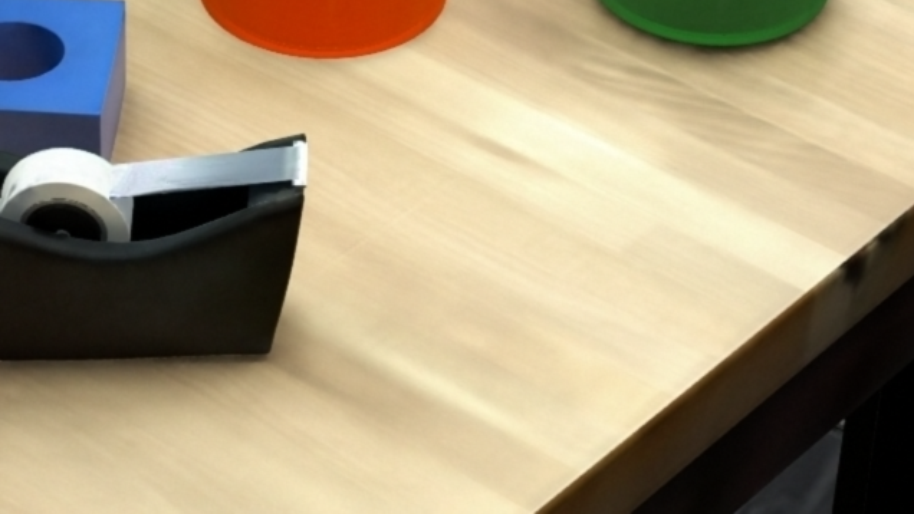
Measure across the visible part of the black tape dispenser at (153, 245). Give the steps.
Real size ≈ 6.7 cm
Edges: (150, 161), (157, 357)
Size in the image = √((157 − 150)² + (357 − 161)²) = 196 px
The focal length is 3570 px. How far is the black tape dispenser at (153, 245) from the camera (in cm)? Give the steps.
Depth = focal length × real size / size in the image = 3570 × 6.7 / 196 = 122.0 cm
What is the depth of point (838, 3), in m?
1.43
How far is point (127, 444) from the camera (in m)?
1.18
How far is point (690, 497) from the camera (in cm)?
129.5
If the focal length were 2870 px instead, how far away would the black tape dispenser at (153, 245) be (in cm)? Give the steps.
Depth = focal length × real size / size in the image = 2870 × 6.7 / 196 = 98.1 cm
